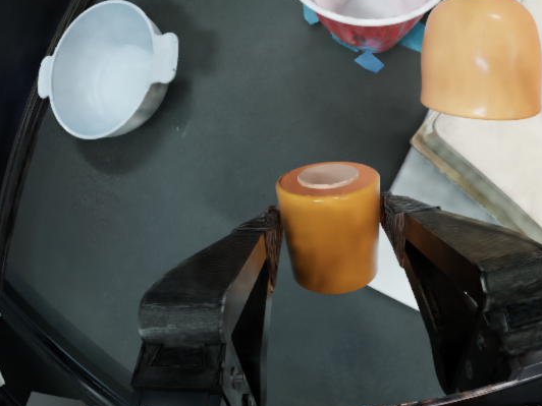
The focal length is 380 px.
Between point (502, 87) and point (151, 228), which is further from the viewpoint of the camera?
point (151, 228)

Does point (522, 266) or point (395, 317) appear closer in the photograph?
point (522, 266)

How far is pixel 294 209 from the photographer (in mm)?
125

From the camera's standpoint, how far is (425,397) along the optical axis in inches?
11.09

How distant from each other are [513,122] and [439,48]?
90 millimetres

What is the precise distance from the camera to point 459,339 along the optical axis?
0.097 m

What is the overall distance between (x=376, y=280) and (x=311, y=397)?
0.421ft

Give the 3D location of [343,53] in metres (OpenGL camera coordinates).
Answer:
(0.056, 0.118, -0.276)

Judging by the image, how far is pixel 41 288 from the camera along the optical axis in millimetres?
380

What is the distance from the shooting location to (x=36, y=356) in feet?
1.318

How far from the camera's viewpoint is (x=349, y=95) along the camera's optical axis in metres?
0.278

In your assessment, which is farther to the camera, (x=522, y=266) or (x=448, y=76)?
(x=448, y=76)

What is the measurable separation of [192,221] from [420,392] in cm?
25.0

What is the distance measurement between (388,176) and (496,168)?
0.124m

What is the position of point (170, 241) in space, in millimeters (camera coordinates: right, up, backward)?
(-90, -35, -328)

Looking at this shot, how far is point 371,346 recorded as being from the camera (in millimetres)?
290

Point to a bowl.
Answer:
(89, 62)

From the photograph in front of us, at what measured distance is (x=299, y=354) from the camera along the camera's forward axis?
30.7cm
